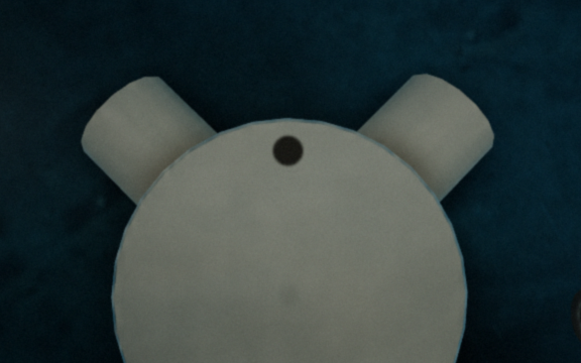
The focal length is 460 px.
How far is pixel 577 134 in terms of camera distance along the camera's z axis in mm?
126

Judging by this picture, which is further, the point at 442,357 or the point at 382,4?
the point at 382,4

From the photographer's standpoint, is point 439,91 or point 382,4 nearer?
point 439,91

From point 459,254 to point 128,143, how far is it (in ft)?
0.227

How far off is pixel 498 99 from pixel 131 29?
10.1 centimetres

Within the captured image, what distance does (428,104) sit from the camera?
99mm

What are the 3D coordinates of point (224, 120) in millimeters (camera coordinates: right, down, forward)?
(-18, -16, 125)

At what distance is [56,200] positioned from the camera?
123 mm

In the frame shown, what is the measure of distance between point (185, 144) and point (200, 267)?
27 mm

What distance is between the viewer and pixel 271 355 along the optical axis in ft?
0.278

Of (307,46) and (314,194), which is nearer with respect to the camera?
(314,194)

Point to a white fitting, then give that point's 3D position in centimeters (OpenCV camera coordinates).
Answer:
(209, 286), at (-1.5, 2.0, 8.5)

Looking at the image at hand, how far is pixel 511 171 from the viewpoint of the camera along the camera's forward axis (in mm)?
125

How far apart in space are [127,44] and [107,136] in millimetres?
40

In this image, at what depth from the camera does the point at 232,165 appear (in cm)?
8.7

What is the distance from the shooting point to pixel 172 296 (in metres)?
0.085

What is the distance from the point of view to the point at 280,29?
0.127 meters

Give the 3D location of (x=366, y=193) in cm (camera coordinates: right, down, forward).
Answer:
(1.4, 0.2, 8.7)
